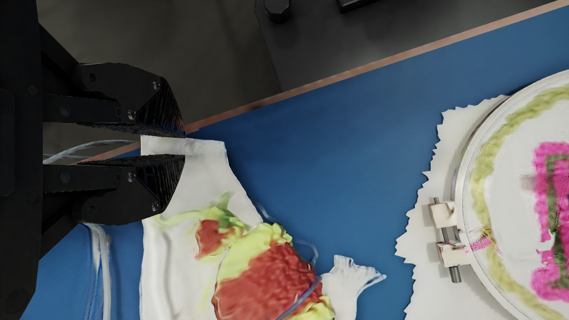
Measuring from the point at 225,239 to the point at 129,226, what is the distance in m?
0.07

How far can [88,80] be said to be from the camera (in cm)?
10.2

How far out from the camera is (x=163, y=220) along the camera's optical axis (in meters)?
0.20

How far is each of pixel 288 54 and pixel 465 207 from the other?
53.5 cm

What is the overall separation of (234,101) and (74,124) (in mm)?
544

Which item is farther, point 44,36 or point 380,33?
point 380,33

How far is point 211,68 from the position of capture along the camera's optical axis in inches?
37.71

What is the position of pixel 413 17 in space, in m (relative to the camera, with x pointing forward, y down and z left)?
(0.612, -0.285, -0.257)

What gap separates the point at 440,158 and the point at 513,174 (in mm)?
37

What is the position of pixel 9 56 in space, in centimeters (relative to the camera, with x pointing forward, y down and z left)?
(6.2, -2.1, 5.6)

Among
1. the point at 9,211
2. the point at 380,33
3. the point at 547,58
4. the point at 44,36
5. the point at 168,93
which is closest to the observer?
the point at 9,211

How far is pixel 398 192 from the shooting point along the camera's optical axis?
0.634 ft

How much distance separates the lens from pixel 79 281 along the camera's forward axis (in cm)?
21.8

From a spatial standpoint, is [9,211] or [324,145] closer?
[9,211]

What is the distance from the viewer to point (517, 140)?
171 mm

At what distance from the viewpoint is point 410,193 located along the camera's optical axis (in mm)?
193

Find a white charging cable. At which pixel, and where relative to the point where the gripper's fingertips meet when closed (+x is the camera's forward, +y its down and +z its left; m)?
(103,248), offset (-0.004, 0.065, 0.046)

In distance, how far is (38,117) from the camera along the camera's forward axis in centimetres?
6.9
